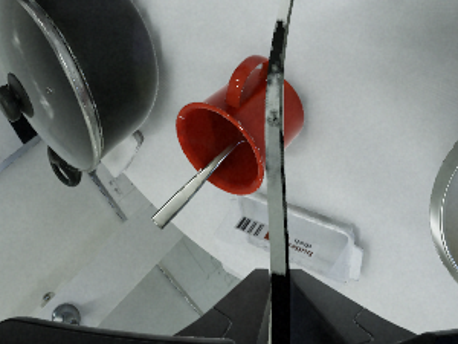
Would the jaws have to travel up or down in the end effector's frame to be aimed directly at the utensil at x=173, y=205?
down
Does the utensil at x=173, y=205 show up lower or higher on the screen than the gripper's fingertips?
higher
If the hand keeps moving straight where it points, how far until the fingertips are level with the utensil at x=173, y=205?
22.7 cm
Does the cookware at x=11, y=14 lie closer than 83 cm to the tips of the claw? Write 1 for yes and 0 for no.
1
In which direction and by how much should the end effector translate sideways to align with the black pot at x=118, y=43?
13.9 cm left
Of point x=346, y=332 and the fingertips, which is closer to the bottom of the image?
point x=346, y=332
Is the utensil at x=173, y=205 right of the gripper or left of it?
left
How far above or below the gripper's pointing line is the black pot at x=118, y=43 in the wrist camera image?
11.5 cm up
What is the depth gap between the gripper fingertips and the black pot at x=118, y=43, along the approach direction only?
25.8 cm
